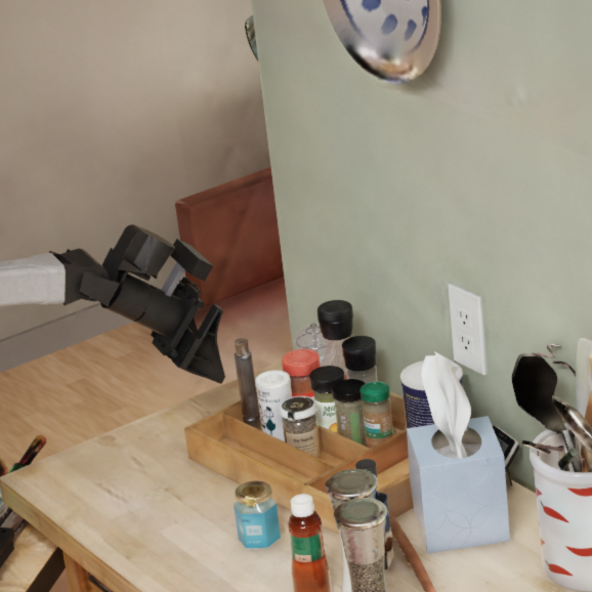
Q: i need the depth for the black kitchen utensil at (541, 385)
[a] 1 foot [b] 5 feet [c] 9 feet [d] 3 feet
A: c
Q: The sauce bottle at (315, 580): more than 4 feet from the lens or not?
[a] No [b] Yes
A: b
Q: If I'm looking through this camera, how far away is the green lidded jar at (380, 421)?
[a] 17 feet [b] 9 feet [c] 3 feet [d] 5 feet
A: b
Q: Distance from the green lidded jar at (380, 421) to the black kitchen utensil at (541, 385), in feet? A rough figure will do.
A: 1 foot
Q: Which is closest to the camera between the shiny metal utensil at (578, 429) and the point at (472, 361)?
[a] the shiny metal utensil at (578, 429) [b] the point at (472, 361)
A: a
